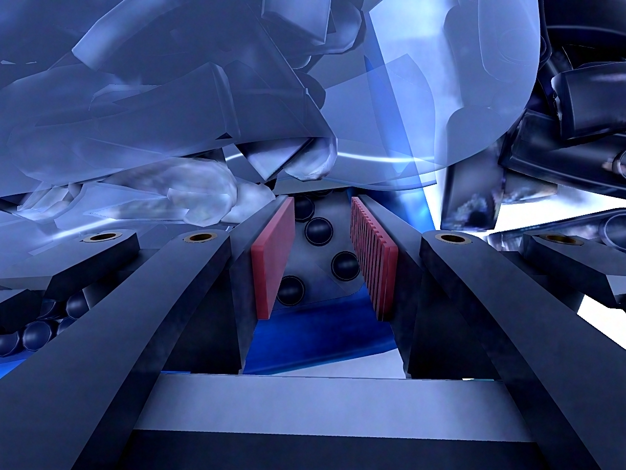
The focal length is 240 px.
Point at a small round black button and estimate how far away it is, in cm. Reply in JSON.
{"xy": [319, 226], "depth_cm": 13.8}
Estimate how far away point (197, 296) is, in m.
0.033
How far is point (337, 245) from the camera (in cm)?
14.1
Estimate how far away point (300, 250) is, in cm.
14.0
